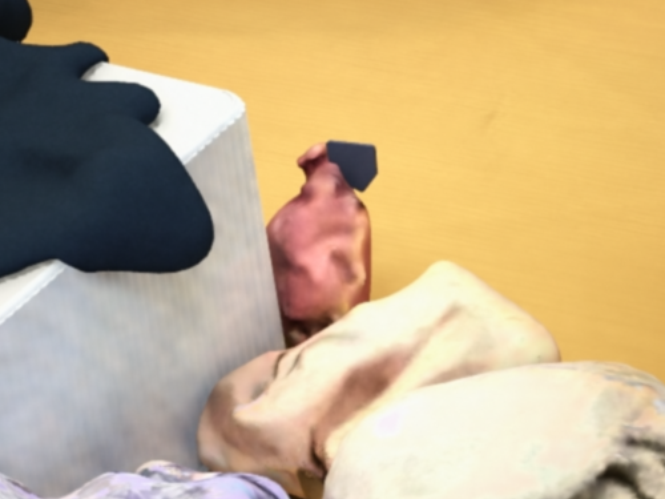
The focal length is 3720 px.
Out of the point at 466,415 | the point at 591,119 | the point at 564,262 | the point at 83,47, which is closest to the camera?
the point at 466,415

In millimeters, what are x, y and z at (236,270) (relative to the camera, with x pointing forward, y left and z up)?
(1773, 46, -10)

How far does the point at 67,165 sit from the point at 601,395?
26.5 centimetres

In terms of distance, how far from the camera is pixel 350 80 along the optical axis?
2.096 meters

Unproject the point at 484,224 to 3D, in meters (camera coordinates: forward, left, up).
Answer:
(1.952, -0.080, 0.013)

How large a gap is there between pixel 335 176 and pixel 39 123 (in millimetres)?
180

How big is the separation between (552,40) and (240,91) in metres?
0.181

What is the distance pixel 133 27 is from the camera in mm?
2174

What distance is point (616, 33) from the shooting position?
211.5cm

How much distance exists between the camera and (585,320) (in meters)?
1.865

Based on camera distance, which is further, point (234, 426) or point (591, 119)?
point (591, 119)

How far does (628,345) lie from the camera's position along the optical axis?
1.842 meters

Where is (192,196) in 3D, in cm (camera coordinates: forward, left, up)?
(167.8, 6.3, 2.4)

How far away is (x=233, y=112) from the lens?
174.9 cm

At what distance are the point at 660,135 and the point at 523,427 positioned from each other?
0.411 m

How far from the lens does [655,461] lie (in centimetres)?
162.5

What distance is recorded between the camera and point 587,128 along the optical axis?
2.027 meters

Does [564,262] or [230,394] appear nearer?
[230,394]

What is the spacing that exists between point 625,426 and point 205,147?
24.4 centimetres

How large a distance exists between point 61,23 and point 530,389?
0.611 meters

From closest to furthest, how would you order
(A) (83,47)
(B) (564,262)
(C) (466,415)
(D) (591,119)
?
(C) (466,415) < (A) (83,47) < (B) (564,262) < (D) (591,119)

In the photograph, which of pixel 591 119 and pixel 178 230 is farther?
pixel 591 119

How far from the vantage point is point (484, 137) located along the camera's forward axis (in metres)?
2.028
